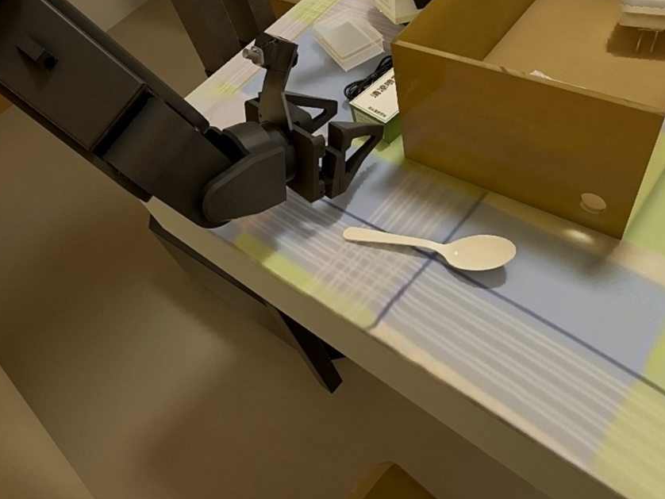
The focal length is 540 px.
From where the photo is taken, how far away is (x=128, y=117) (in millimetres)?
383

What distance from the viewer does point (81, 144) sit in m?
0.36

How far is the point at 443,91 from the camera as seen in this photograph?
43.8 centimetres

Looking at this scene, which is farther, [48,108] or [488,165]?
[488,165]

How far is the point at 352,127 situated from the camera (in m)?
0.47

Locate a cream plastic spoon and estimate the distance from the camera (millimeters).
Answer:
(485, 245), 449 millimeters

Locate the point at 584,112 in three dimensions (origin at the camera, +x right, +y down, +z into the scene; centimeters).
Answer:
(17.1, -9.3, 36.7)

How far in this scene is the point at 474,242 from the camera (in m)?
0.46

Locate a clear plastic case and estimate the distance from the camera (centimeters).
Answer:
(359, 36), 63.3 centimeters

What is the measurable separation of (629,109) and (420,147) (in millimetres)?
199

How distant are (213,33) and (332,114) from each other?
1.468 feet

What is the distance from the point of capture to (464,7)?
50.5 cm

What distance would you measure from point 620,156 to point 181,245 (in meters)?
1.03

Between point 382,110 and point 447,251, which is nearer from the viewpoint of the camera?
point 447,251

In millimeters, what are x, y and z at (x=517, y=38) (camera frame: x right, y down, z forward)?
(204, -233, 594)

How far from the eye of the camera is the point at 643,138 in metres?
0.35

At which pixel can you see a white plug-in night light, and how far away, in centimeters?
[654,13], 50.8 centimeters

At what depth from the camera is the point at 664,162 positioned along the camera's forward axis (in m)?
0.44

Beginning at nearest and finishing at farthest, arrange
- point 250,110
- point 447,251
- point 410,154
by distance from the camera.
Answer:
1. point 447,251
2. point 250,110
3. point 410,154

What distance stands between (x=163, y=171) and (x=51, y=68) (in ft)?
0.32
